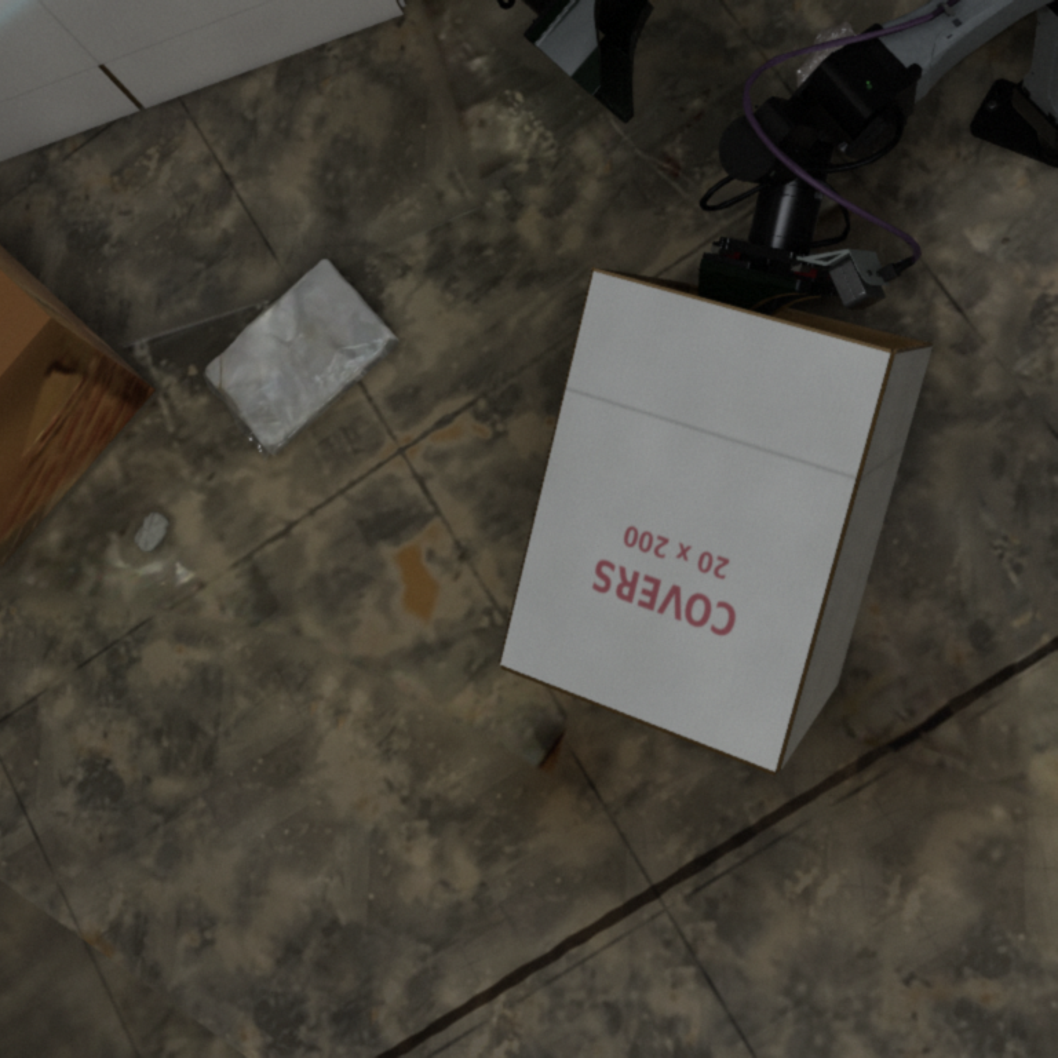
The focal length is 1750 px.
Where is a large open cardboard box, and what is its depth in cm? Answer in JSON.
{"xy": [659, 526], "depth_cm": 154.0}
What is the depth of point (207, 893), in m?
2.053
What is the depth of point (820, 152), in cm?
154.1
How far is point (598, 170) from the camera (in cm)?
209.5
